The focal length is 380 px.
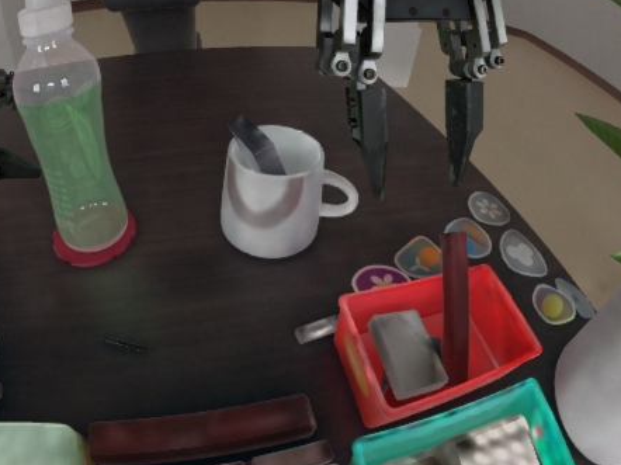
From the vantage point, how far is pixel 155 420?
20.6 cm

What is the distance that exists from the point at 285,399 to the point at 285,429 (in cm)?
2.1

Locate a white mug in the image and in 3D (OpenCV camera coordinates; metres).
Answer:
[276, 217], at (-0.029, -0.013, 0.314)

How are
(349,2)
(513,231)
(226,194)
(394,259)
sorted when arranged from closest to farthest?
(349,2), (226,194), (394,259), (513,231)

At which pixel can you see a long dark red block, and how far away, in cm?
[211, 437], 20.6 cm

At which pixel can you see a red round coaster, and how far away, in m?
(92, 257), 0.308 m

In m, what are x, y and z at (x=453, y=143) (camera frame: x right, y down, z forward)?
(0.081, -0.048, 0.199)

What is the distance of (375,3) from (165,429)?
25.7 centimetres

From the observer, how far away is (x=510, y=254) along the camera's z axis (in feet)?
1.305

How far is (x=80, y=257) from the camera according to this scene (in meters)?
0.306

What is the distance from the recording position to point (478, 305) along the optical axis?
0.316 metres

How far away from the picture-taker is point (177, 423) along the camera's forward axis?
0.208 metres

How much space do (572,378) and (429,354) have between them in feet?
0.470

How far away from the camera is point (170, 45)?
0.802 meters

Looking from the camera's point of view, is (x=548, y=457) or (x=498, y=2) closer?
(x=498, y=2)

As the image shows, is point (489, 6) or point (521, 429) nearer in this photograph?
point (489, 6)

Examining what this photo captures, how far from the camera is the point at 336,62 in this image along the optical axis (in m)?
0.149

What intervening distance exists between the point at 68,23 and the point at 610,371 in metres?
0.461

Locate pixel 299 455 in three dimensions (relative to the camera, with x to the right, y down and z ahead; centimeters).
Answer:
(-0.3, 12.8, 19.2)

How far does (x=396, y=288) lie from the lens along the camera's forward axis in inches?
10.86
